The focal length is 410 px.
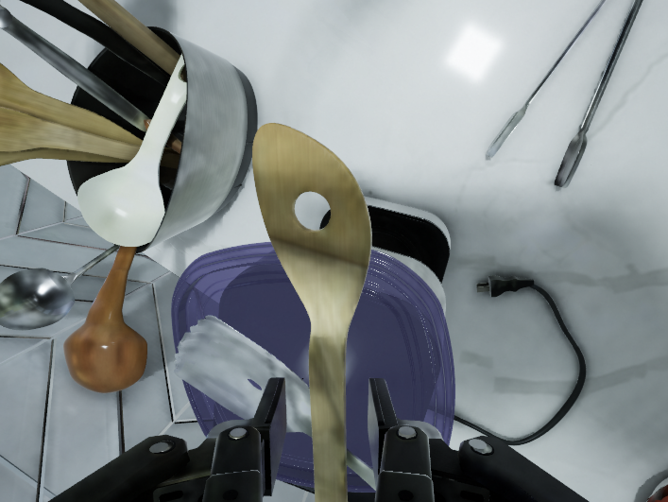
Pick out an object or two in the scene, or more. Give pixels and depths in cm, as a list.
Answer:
- skimmer [95,85]: 34.9 cm
- white cooking utensil [123,218]: 42.2 cm

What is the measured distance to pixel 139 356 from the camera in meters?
0.386

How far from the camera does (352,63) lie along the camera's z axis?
43.9 centimetres

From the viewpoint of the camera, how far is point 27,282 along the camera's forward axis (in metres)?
0.391

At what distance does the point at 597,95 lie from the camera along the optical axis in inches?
14.89

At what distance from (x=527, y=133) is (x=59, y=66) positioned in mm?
418

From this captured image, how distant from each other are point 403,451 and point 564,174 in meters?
0.388

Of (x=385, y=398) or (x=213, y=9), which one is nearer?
(x=385, y=398)

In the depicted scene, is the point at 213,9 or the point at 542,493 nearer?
the point at 542,493

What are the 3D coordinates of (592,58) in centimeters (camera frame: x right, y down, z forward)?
(23.7, -17.7, 38.1)

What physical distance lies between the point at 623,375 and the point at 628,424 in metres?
0.064

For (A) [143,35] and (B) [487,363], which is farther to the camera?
(B) [487,363]

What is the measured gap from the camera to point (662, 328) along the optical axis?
0.433 metres

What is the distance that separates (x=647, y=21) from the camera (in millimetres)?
362

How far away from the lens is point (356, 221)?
0.655ft

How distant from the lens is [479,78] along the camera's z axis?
41.1 cm

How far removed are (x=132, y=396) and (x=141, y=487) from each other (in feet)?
1.169

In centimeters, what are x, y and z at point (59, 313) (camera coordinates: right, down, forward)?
(-25.7, 5.9, 38.9)
